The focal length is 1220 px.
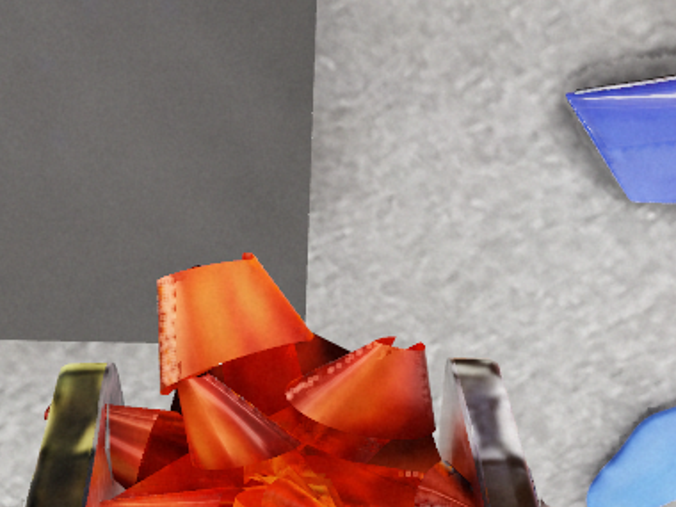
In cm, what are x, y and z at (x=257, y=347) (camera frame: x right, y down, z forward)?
(-1.0, 1.2, 14.8)

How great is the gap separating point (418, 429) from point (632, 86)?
15.6 centimetres

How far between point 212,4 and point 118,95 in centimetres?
2.5

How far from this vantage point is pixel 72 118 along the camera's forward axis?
227mm

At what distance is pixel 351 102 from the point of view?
0.950ft

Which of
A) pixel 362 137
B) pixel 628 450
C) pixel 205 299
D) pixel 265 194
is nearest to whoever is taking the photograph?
pixel 205 299

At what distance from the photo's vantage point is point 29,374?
0.322 meters

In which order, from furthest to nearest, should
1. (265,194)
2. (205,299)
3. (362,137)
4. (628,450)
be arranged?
(628,450), (362,137), (265,194), (205,299)

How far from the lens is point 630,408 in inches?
13.05

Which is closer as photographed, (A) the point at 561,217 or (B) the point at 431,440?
(B) the point at 431,440

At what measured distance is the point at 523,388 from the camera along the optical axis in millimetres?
327

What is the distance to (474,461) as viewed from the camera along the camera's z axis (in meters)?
0.143

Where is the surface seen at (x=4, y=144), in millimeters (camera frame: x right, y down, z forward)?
(-63, -21, 229)

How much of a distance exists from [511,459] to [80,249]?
0.123 meters

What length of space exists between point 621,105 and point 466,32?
0.127 ft

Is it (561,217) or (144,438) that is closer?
(144,438)

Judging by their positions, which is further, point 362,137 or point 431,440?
point 362,137

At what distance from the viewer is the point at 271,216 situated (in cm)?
23.8

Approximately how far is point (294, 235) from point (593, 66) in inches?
3.58

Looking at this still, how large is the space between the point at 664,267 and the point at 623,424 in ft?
0.158

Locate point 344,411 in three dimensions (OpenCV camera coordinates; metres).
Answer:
(0.001, 0.019, 0.143)

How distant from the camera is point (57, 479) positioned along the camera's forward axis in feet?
0.452

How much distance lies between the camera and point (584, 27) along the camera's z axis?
283 millimetres
